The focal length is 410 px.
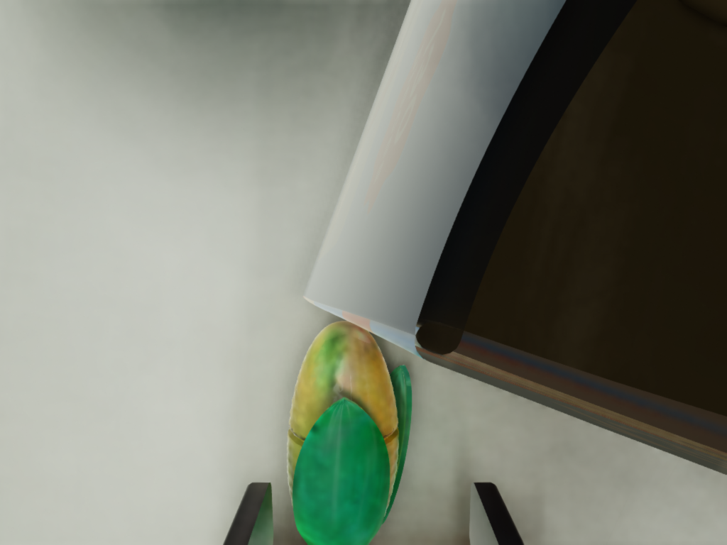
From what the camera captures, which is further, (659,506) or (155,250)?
(659,506)

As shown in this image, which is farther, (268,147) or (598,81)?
(598,81)

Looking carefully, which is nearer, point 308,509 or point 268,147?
point 308,509

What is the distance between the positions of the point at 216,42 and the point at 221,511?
0.183m

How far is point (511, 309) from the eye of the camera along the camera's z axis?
0.178 metres

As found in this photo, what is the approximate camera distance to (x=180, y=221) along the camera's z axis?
0.160 metres

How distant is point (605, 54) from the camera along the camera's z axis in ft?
0.627

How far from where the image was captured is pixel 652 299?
0.627 feet

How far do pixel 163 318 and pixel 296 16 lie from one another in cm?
13.3

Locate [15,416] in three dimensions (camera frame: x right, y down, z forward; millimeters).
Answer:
(-124, 51, 147)

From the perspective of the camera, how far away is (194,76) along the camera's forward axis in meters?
0.163

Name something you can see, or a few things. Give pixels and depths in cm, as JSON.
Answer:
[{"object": "green yellow toy food", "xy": [354, 441], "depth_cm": 12.6}]

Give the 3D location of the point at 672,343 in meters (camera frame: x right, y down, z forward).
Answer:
(0.144, 0.033, 0.193)

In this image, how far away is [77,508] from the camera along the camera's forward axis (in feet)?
0.491

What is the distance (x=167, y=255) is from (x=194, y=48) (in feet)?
0.270

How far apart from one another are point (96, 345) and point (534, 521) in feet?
0.635

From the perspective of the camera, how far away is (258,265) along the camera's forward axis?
16.5cm

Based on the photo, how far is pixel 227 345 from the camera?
0.529 ft
